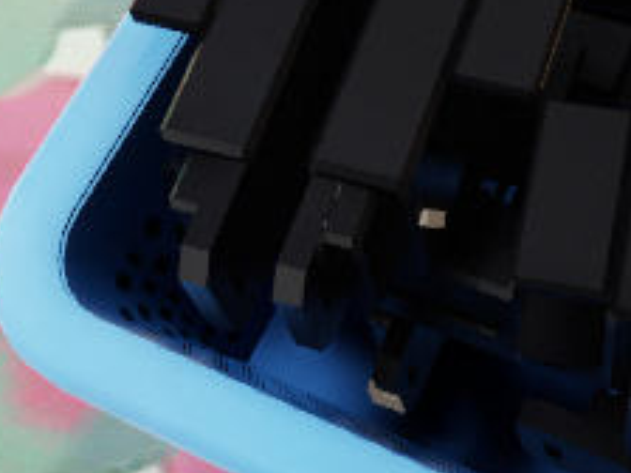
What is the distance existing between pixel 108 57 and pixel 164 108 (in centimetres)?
1.2

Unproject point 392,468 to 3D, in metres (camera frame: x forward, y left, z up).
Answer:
(0.175, -0.010, -0.029)

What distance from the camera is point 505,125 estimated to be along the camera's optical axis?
200 mm

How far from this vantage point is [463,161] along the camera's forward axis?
7.80 inches

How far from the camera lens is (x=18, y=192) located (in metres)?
0.211

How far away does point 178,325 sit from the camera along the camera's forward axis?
237 mm

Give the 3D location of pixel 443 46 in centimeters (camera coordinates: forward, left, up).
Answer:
(17.8, -1.7, 2.5)

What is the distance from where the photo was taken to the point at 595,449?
184 millimetres

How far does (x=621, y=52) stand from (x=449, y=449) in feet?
0.256

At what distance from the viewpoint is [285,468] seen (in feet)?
0.584

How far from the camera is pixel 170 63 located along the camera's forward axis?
22.1 cm

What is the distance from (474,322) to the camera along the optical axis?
20.4 centimetres

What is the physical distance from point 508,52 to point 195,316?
8.8 cm

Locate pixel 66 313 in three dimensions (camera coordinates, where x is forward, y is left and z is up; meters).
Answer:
(0.199, 0.036, -0.011)

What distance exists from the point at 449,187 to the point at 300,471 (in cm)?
4.5

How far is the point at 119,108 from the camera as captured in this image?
21.6 cm
